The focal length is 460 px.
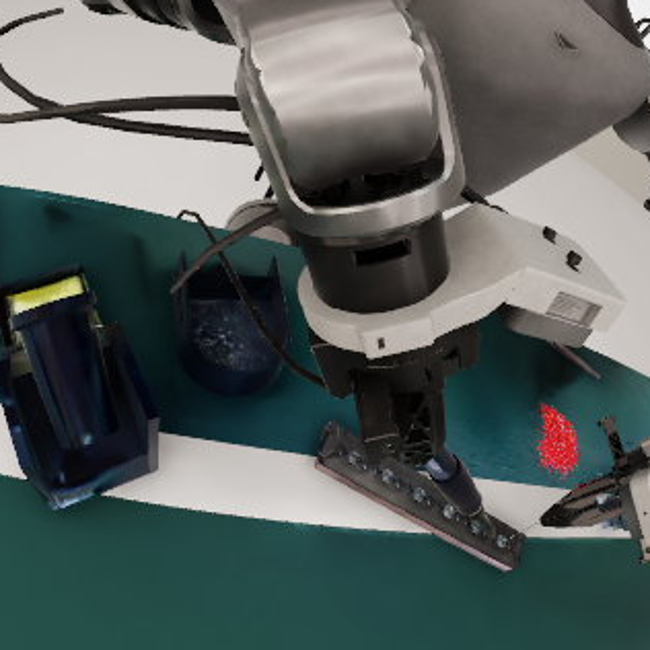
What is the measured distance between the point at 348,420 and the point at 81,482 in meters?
0.202

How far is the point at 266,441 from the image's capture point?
12.35 inches

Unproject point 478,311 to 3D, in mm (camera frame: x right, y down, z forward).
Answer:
(50, -5, 145)

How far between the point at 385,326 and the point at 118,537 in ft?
0.717

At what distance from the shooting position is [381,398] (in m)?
0.153

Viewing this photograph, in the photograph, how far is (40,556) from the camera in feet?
0.697

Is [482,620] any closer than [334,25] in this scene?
No

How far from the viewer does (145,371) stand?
30.7 centimetres

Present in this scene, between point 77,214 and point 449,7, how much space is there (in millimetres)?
340

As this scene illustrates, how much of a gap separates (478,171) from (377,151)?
33.2 centimetres

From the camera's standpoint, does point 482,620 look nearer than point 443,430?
No

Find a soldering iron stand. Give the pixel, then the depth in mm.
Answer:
(93, 424), 195 mm

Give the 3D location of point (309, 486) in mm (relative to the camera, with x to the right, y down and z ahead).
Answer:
(-10, 113, 307)

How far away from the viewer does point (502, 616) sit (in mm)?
305

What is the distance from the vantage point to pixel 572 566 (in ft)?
1.180

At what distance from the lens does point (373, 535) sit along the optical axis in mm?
305

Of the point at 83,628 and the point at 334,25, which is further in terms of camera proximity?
the point at 83,628

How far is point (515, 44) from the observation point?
0.880ft
